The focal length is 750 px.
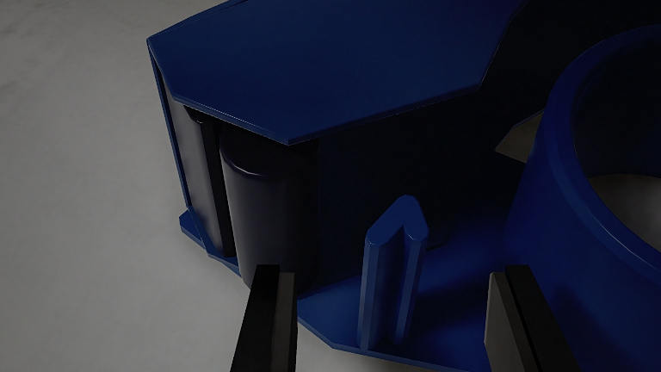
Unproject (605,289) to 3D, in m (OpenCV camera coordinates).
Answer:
(0.050, 0.019, 0.138)

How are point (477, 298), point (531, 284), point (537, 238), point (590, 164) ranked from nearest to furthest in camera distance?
point (531, 284)
point (537, 238)
point (477, 298)
point (590, 164)

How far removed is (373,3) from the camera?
0.15 metres

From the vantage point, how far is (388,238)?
0.438ft

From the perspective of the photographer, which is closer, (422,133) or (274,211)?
(274,211)

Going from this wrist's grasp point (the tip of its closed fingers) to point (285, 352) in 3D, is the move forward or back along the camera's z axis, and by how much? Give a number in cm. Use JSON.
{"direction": "back", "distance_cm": 2.2}

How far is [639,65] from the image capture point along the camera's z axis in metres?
0.17

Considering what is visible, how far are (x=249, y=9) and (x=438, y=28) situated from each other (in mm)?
38

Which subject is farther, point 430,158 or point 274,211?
point 430,158

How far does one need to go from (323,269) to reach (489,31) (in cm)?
6.6

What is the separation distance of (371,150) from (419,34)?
5.6 centimetres

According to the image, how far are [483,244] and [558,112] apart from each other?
0.05 m

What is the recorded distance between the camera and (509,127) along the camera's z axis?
0.20m

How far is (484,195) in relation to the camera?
0.631 ft

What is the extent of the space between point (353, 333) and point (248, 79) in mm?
64

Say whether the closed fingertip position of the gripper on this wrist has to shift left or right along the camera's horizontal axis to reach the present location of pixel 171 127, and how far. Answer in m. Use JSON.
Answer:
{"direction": "left", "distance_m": 0.046}

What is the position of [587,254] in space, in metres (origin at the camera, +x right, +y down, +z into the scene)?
(0.047, 0.012, 0.137)

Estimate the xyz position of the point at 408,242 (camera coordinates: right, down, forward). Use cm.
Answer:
(1.4, 1.0, 13.5)

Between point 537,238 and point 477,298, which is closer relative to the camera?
point 537,238

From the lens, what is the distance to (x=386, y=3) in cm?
15.2

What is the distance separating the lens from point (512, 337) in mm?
118

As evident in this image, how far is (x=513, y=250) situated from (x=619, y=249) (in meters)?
0.04

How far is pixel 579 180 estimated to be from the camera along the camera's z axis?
0.453 feet

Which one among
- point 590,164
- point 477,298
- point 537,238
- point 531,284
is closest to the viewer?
point 531,284

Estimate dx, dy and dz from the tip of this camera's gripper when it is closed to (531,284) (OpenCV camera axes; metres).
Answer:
(0.024, -0.004, -0.008)

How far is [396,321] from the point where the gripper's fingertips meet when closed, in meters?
0.02

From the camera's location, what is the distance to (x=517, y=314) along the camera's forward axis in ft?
0.40
